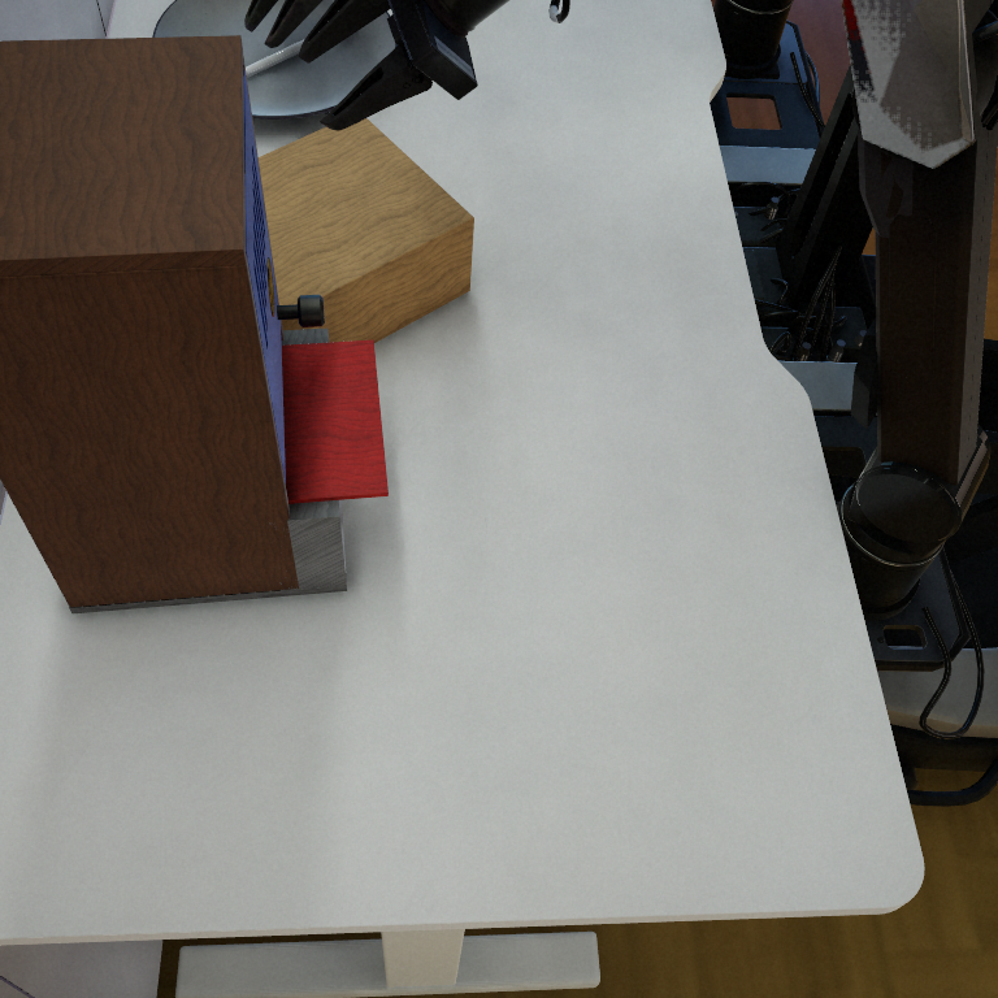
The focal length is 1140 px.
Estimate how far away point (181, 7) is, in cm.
107.2
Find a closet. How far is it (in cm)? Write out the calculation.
Pixel: (135, 508)
Endpoints: (135, 37), (179, 605)
Size in the image = sqrt((179 - 135)^2 + (605 - 37)^2) = 570 px
Actual size ≈ 34.5 cm
Depth = focal length * actual size / size in the image = 1140 * 34.5 / 570 = 69.0 cm
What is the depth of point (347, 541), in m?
0.791
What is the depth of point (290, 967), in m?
1.314
